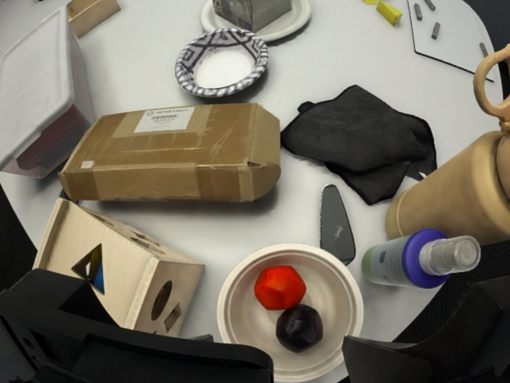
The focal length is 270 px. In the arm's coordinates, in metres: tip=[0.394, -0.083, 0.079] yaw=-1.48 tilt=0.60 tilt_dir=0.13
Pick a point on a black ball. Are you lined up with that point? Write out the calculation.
Black ball: at (306, 333)
Where the gripper would land, going straight down: (280, 308)
Offset right in the picture ≈ 0.029 m
Offset up in the picture ≈ -0.028 m
Picture right, in the arm's axes = (cos(yaw), sin(yaw)) = (cos(-1.48), sin(-1.48)) = (0.091, -0.996)
Picture up, in the arm's axes = (-sin(yaw), cos(yaw)) = (0.996, 0.091)
Move = offset right × picture right + offset up × picture up = 0.029 × (0.091, -0.996) + (-0.028) × (0.996, 0.091) = (-0.025, -0.031) m
New position = tip + move = (0.394, -0.083) + (-0.025, -0.031) = (0.369, -0.114) m
Length of the move = √((-0.025)² + (-0.031)²) = 0.040 m
Lined up (within 0.02 m)? 0.040 ≥ 0.02, so no
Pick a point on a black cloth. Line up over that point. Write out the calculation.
Black cloth: at (350, 135)
Where the gripper would land, going straight down: (280, 308)
Offset right in the picture ≈ 0.089 m
Offset up in the picture ≈ 0.213 m
Picture right, in the arm's axes = (cos(yaw), sin(yaw)) = (cos(-1.48), sin(-1.48)) = (0.091, -0.996)
Picture up, in the arm's axes = (-sin(yaw), cos(yaw)) = (0.996, 0.091)
Move = offset right × picture right + offset up × picture up = 0.089 × (0.091, -0.996) + 0.213 × (0.996, 0.091) = (0.220, -0.069) m
New position = tip + move = (0.394, -0.083) + (0.220, -0.069) = (0.614, -0.152) m
Length of the move = √(0.220² + (-0.069)²) = 0.231 m
Lined up before moving (within 0.02 m)? 0.231 ≥ 0.02, so no
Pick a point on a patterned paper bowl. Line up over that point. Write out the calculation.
Patterned paper bowl: at (244, 63)
Where the gripper would land, going straight down: (280, 308)
Offset right in the picture ≈ -0.068 m
Offset up in the picture ≈ 0.366 m
Picture right, in the arm's axes = (cos(yaw), sin(yaw)) = (cos(-1.48), sin(-1.48)) = (0.091, -0.996)
Picture up, in the arm's axes = (-sin(yaw), cos(yaw)) = (0.996, 0.091)
Move = offset right × picture right + offset up × picture up = -0.068 × (0.091, -0.996) + 0.366 × (0.996, 0.091) = (0.358, 0.101) m
New position = tip + move = (0.394, -0.083) + (0.358, 0.101) = (0.752, 0.018) m
Length of the move = √(0.358² + 0.101²) = 0.372 m
Lined up before moving (within 0.02 m)? 0.372 ≥ 0.02, so no
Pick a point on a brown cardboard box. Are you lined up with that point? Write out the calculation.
Brown cardboard box: at (231, 143)
Where the gripper would land, going straight down: (280, 308)
Offset right in the picture ≈ -0.055 m
Offset up in the picture ≈ 0.175 m
Picture right, in the arm's axes = (cos(yaw), sin(yaw)) = (cos(-1.48), sin(-1.48)) = (0.091, -0.996)
Picture up, in the arm's axes = (-sin(yaw), cos(yaw)) = (0.996, 0.091)
Move = offset right × picture right + offset up × picture up = -0.055 × (0.091, -0.996) + 0.175 × (0.996, 0.091) = (0.169, 0.071) m
New position = tip + move = (0.394, -0.083) + (0.169, 0.071) = (0.563, -0.012) m
Length of the move = √(0.169² + 0.071²) = 0.183 m
Lined up (within 0.02 m)? 0.183 ≥ 0.02, so no
